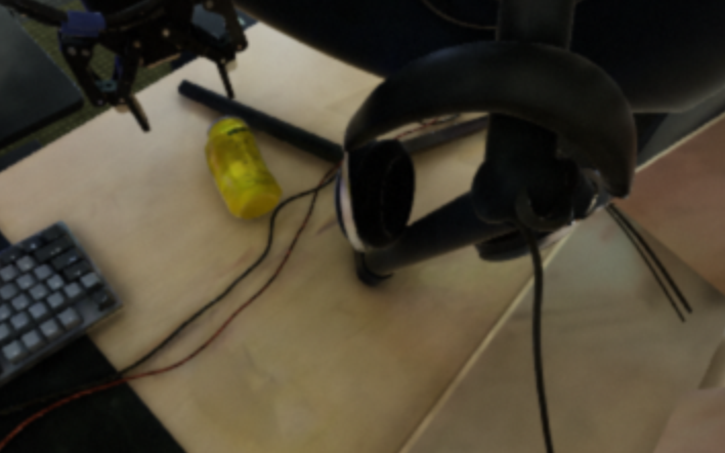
Which is closer to the camera if you compare the yellow can @ (246,165) and the surface at (37,296)?
A. the surface at (37,296) B. the yellow can @ (246,165)

A.

How far into the scene is the surface at (93,406), counting from the camera?
A. 33 centimetres B. 19 centimetres C. 58 centimetres D. 11 centimetres

A.

Judging from the image, how far is the surface at (623,267) from the surface at (93,406)?
A. 131 centimetres B. 73 centimetres

B.

Tell me the distance between the camera and the surface at (84,228).
A. 30 centimetres B. 14 centimetres C. 21 centimetres D. 43 centimetres

D.

How far is the surface at (70,185) from me, looking through this camera?
A. 45 centimetres B. 26 centimetres C. 77 centimetres

A.

